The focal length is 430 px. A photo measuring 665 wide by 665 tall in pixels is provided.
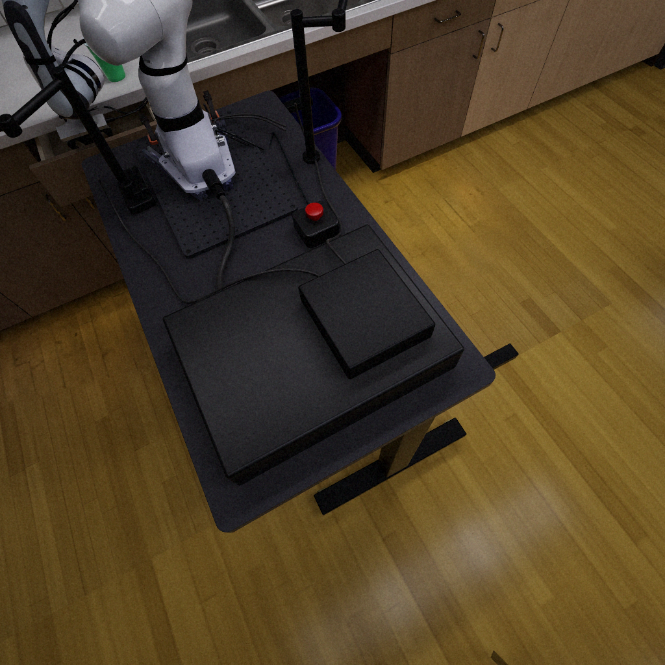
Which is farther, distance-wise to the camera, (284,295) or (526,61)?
(526,61)

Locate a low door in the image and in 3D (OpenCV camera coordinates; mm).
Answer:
[514, 78], at (915, -1278, 2176)

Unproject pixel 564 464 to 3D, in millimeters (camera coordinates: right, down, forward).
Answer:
(855, 486, 1595)

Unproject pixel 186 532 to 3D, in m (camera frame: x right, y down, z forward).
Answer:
(-0.519, 0.713, 1.537)

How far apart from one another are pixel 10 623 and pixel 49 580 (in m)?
0.16

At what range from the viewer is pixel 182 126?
1029 millimetres

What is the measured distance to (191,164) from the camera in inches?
41.40

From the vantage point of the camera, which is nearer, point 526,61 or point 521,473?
point 521,473

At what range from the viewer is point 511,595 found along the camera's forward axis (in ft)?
4.63

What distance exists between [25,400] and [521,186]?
253.4cm

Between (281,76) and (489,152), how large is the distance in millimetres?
1325

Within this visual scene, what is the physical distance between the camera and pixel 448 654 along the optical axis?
4.407 feet

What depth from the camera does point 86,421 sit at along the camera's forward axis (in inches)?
68.72

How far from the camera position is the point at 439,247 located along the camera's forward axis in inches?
82.19

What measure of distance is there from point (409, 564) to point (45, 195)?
1.78 meters

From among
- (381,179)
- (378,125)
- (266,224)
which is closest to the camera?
(266,224)

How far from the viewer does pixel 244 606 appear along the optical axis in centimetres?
142.6

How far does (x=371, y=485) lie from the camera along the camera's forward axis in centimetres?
149.3
